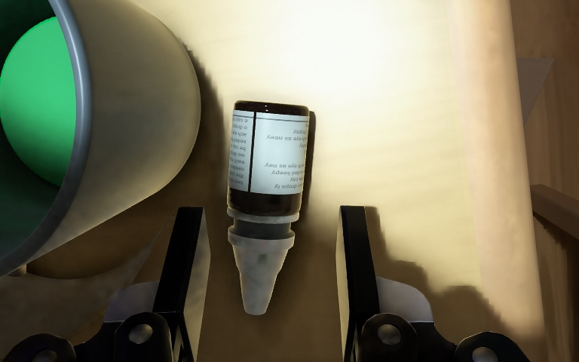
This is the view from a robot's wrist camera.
Can you tell how far the point at (x=522, y=83) is from the camera?
[1] 89.2 centimetres
[2] 284.3 centimetres
[3] 159.2 centimetres
Answer: 1
distance from camera to the point at (x=338, y=142)?
[1] 36.3 centimetres
[2] 18.9 centimetres
Answer: 2
what depth is the point at (x=213, y=191) at
[1] 19.9 centimetres
[2] 9.6 centimetres
Answer: 1
At what distance from the camera does the point at (x=32, y=100) appear?
[1] 18.0 centimetres
[2] 8.3 centimetres
[3] 38.9 centimetres
Answer: 1
I'd like the distance from the camera to the point at (x=330, y=97).
[1] 18.7 centimetres
[2] 9.9 centimetres
[3] 35.4 centimetres
Answer: 1
